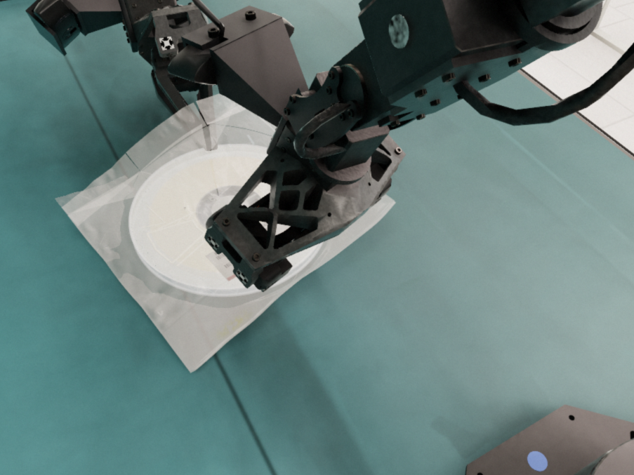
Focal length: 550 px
* **nearest to cam (the spot at x=480, y=134|the spot at x=295, y=429):** the spot at x=295, y=429
* **the spot at x=15, y=125 compared to the spot at x=563, y=351, nearer:** the spot at x=563, y=351
* **the spot at x=539, y=276 distance to camera:** 47.8 cm
* **camera depth of the spot at x=426, y=57:** 18.4 cm
* **the spot at x=560, y=224 depth estimate:** 51.8 cm
